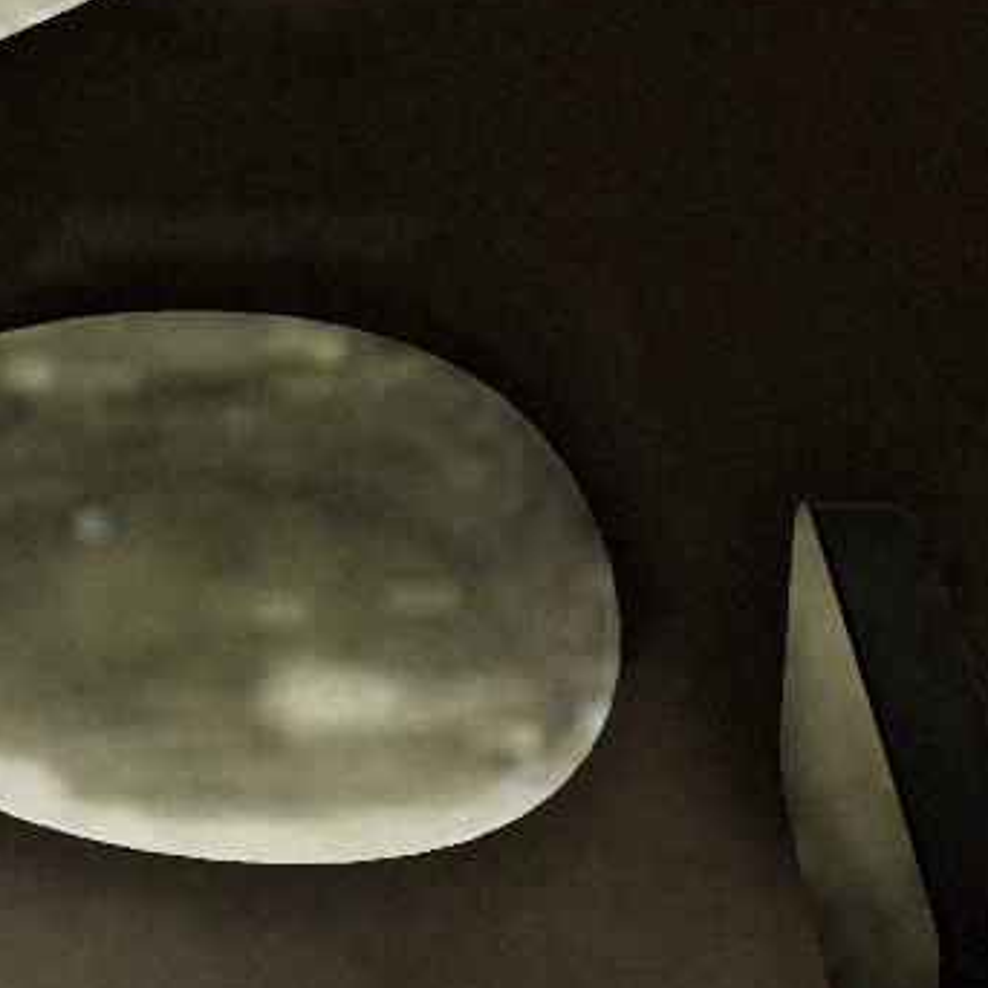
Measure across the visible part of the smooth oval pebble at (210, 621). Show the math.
True size ≈ 3.5 cm
Endpoints: (210, 312), (210, 857)
Size in the image = 857 - 312 = 545 px
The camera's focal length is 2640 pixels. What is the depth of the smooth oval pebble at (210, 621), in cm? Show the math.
Distance = focal length · true size / size in the image = 2640 · 3.5 / 545 = 17.0 cm
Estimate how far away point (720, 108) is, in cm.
18.8
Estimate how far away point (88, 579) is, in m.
0.168
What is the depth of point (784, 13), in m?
0.189
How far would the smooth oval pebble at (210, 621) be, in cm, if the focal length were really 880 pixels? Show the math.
Distance = focal length · true size / size in the image = 880 · 3.5 / 545 = 5.7 cm
